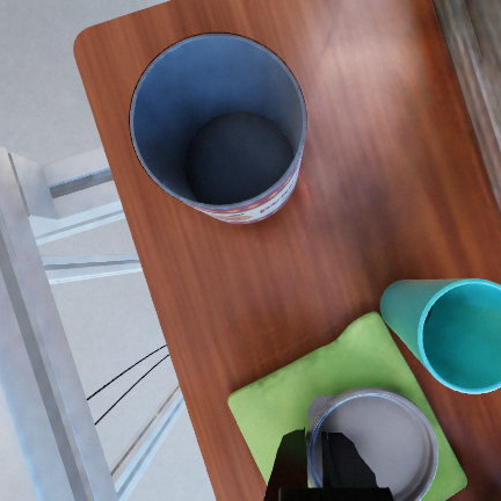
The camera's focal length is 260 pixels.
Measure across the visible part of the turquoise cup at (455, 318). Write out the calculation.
Actual span ≈ 4.0 cm
Edges: (455, 278), (455, 390)
Span in the image = 390 - 278 = 112 px
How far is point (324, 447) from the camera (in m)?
0.117
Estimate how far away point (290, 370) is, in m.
0.139
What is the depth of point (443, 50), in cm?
14.8
